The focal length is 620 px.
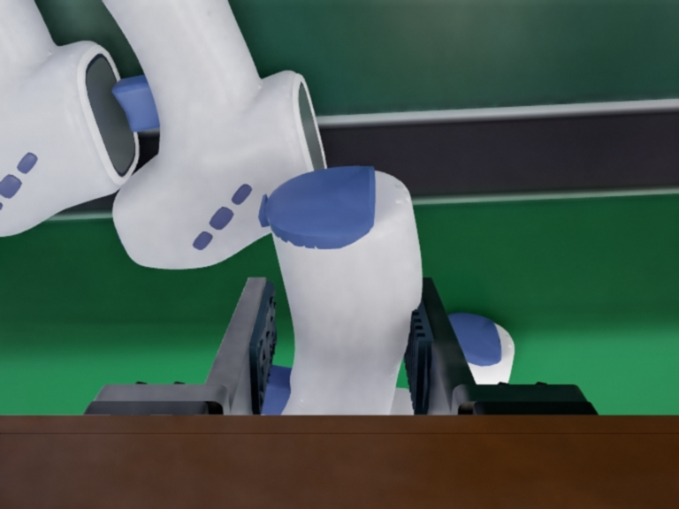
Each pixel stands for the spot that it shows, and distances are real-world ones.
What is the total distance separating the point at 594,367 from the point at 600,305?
50 millimetres

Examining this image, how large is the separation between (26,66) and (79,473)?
148 millimetres

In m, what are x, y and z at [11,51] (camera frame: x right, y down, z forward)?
(-0.102, -0.063, 0.192)

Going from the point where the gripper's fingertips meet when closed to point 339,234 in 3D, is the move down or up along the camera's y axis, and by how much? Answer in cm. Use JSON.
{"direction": "up", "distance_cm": 2.3}

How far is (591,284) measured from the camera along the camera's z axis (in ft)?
1.018

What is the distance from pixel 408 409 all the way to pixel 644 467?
0.123 metres

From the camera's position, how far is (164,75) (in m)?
0.196

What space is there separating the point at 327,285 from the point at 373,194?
26mm

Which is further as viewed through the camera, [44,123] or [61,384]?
[61,384]

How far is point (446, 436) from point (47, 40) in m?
0.178

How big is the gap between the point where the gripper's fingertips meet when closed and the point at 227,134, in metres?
0.069

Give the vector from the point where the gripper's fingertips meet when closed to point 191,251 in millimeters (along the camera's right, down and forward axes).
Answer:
(-57, -20, 36)

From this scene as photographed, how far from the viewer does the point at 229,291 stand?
0.314 meters

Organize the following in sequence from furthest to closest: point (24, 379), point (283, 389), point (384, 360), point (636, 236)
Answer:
point (24, 379)
point (636, 236)
point (283, 389)
point (384, 360)

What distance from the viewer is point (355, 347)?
0.572ft

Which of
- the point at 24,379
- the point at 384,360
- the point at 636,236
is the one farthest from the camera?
the point at 24,379

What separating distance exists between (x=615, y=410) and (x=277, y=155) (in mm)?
285

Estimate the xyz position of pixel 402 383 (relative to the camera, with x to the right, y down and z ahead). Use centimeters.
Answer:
(3.7, 7.6, 36.1)

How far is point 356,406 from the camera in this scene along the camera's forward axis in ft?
0.640

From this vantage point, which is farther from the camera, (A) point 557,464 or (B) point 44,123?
(B) point 44,123

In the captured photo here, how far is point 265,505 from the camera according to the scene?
92 millimetres

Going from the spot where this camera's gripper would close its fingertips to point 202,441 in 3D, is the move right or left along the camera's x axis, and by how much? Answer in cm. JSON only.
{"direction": "left", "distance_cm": 2.4}

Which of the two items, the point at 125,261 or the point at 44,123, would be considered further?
the point at 125,261

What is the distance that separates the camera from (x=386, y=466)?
0.328 feet

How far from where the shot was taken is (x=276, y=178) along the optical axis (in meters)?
0.211

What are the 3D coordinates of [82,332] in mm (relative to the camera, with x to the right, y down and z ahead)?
(-139, 42, 334)

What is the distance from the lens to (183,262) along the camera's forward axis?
0.240m
